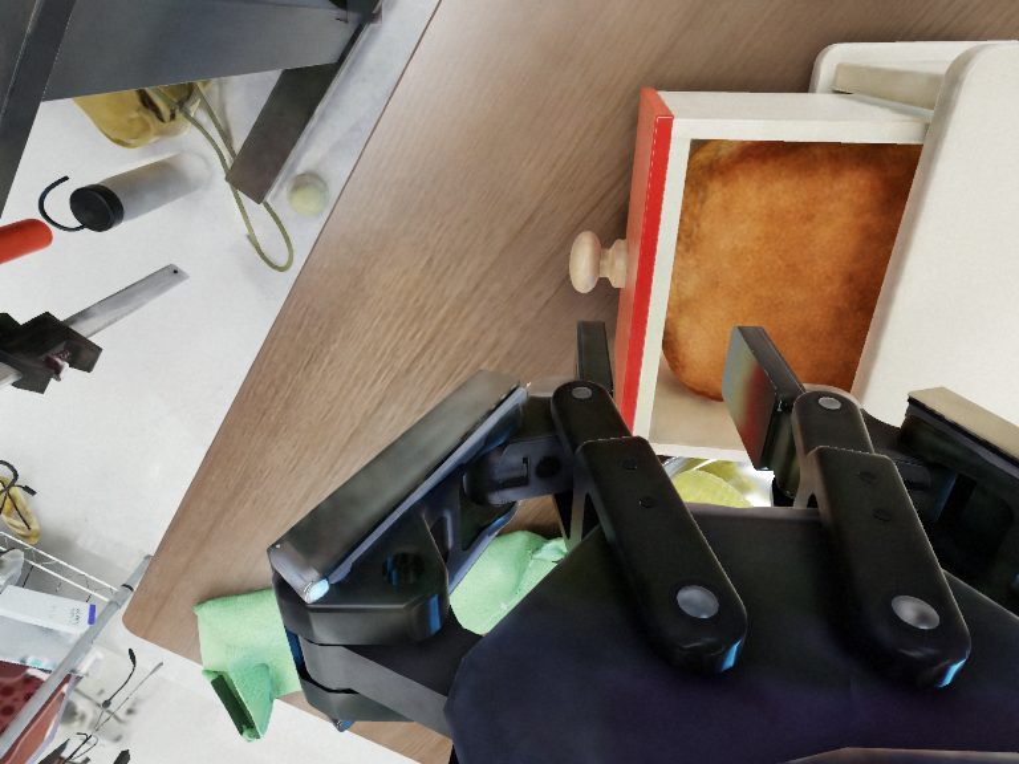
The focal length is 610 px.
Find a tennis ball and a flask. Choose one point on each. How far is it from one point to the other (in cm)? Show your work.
Tennis ball: pixel (316, 199), depth ≈ 93.4 cm
Flask: pixel (101, 204), depth ≈ 76.8 cm
Offset across the image ≈ 22.7 cm
Depth offset = 93.4 − 76.8 = 16.6 cm
Total distance = √(offset across the image² + depth offset²) = √(22.7² + 16.6²) = 28.1 cm
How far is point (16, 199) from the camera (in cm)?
103.9
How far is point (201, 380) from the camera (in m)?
1.197
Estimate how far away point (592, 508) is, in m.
0.103
